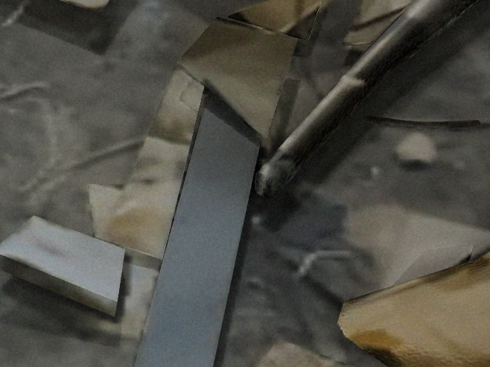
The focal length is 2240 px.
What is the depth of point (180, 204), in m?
0.706
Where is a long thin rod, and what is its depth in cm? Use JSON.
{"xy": [268, 184], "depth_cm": 71.1}
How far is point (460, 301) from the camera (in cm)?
66.6
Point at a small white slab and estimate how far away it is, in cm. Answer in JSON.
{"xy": [86, 278], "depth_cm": 67.8}
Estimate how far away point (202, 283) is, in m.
0.682
